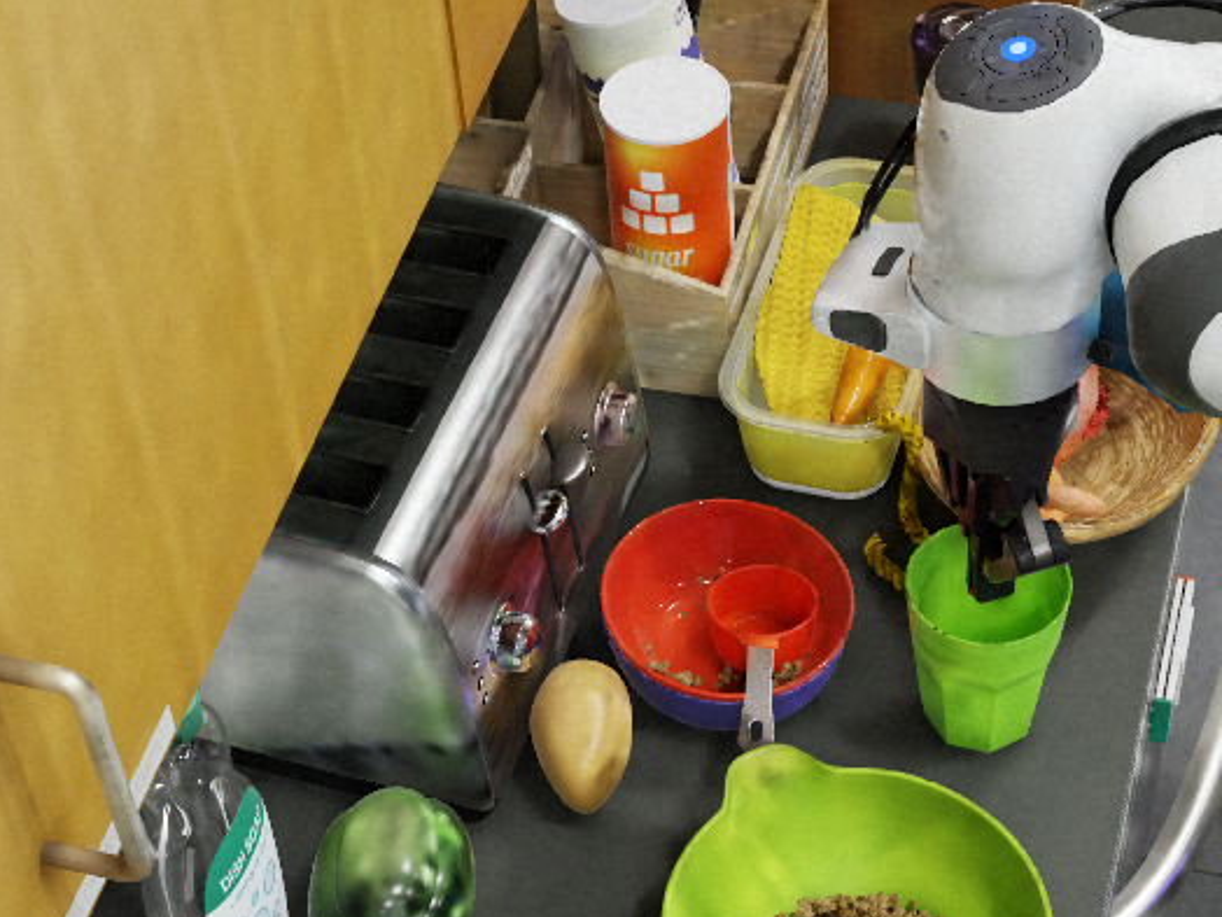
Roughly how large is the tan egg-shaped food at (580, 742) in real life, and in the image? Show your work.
True span ~ 8.2 cm
Opposite edges: (580, 660), (580, 811)
Span in the image = 811 - 660 = 151 px
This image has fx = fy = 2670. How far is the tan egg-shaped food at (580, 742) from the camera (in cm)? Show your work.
Distance from the camera = focal length * true span / span in the image = 2670 * 8.2 / 151 = 145.0 cm
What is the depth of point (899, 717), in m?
1.481
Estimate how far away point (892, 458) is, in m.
1.575
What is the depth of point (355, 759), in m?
1.444
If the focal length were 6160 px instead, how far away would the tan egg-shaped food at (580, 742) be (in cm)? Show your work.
Distance from the camera = focal length * true span / span in the image = 6160 * 8.2 / 151 = 334.5 cm
